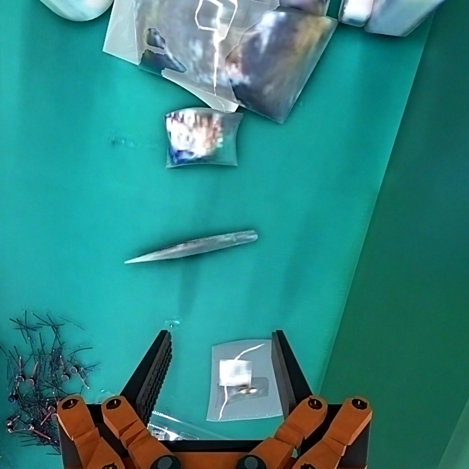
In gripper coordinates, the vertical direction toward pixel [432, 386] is down.
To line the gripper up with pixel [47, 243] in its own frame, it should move 13.5cm left and 6.4cm up.
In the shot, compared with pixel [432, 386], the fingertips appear higher.
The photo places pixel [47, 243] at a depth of 21.7cm.
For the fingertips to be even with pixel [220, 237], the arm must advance 1.4cm.
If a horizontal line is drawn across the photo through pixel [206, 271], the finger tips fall below it.
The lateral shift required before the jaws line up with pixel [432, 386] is 17.2cm right.
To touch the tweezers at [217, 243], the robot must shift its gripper 0.4cm left, 6.6cm up and 1.4cm forward.
